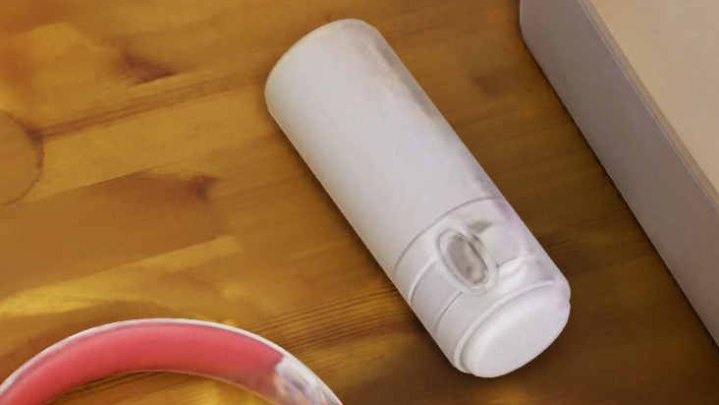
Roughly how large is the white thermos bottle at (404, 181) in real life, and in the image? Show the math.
Actual span ≈ 18.8 cm
Opposite edges: (298, 40), (535, 356)
Span in the image = √((535 - 298)² + (356 - 40)²) = 395 px
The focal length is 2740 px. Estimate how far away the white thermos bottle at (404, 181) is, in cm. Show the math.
Depth = focal length × actual span / span in the image = 2740 × 18.8 / 395 = 130.4 cm
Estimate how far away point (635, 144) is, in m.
1.28
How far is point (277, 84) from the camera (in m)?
1.30
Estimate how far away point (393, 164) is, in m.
1.27
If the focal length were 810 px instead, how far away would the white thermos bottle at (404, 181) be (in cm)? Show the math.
Depth = focal length × actual span / span in the image = 810 × 18.8 / 395 = 38.6 cm
